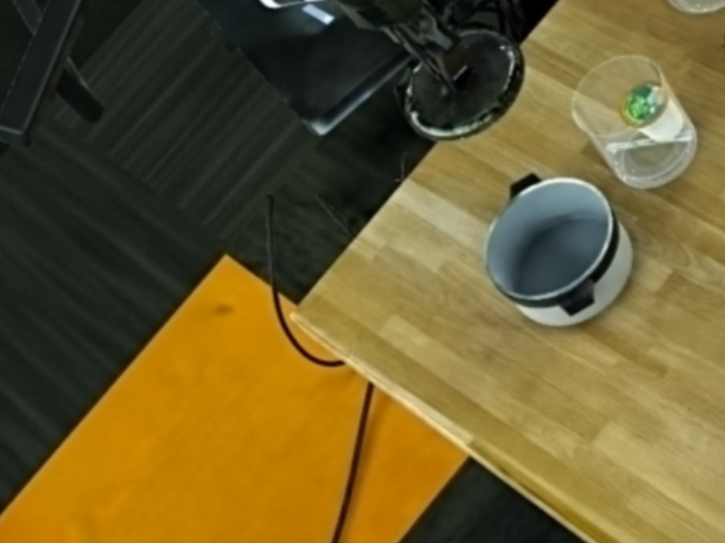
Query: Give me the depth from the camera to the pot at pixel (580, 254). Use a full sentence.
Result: From where the picture was taken, the pot at pixel (580, 254) is about 6.1 feet away.
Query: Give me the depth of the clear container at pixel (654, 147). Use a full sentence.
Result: From where the picture was taken, the clear container at pixel (654, 147) is about 6.0 feet away.
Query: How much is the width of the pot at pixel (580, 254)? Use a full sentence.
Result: The physical width of the pot at pixel (580, 254) comes out to 0.4 feet.
